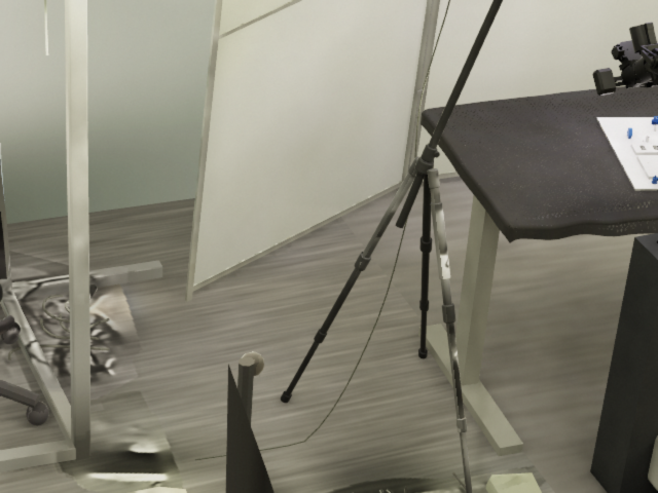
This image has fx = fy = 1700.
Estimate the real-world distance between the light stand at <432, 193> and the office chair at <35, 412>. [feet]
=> 4.1 feet
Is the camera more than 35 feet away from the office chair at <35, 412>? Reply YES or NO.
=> NO
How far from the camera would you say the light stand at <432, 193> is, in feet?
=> 13.6 feet
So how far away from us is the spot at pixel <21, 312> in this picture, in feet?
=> 16.2 feet
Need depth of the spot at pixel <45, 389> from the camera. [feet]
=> 15.2 feet
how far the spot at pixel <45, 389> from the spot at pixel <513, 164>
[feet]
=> 4.6 feet
